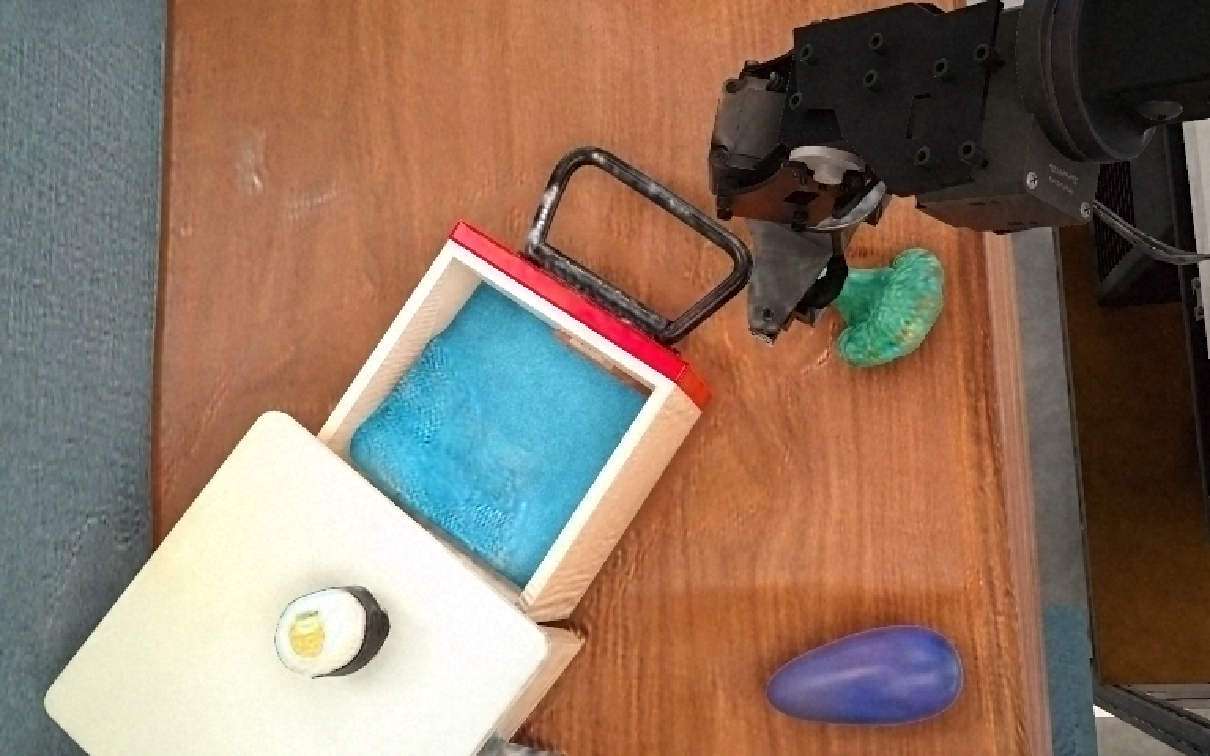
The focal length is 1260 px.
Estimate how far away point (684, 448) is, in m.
0.565
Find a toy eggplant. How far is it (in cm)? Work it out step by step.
Pixel: (878, 674)
Edge pixels: (773, 675), (962, 675)
Apparent span = 962 - 773 = 189 px
Actual span: about 7.6 cm
Distance = focal length * actual span / apparent span = 1260 * 7.6 / 189 = 50.7 cm
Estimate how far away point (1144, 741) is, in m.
1.118
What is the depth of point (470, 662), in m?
0.465
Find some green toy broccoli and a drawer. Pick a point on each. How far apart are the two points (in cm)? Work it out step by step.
Green toy broccoli: pixel (873, 336), depth: about 53.4 cm
Drawer: pixel (627, 326), depth: about 49.1 cm
Difference in the image plane: about 10.5 cm
Depth difference = 53.4 - 49.1 = 4.3 cm
Straight-line distance = sqrt(difference in the image plane^2 + depth difference^2) = sqrt(10.5^2 + 4.3^2) = 11.3 cm
